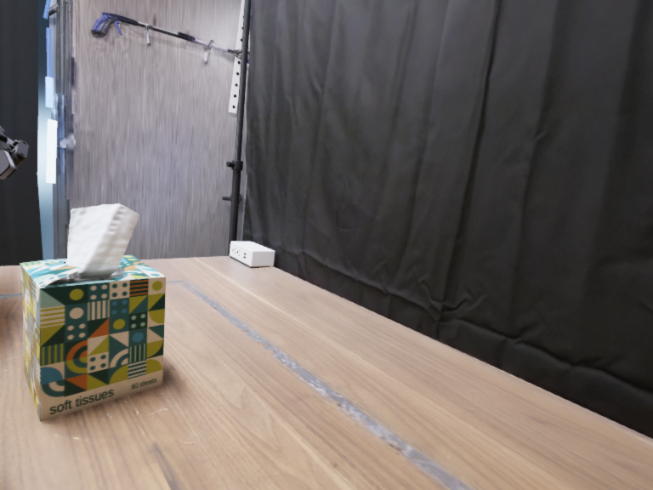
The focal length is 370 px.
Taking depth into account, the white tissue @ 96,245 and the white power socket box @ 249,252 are 62.0 cm apart.
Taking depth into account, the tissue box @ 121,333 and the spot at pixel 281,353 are 21.7 cm apart.
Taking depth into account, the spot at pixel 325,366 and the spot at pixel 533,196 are 36.9 cm apart.
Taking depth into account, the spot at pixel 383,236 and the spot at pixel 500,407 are 37.2 cm apart.
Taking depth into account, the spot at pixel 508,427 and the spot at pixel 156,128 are 209.1 cm apart.
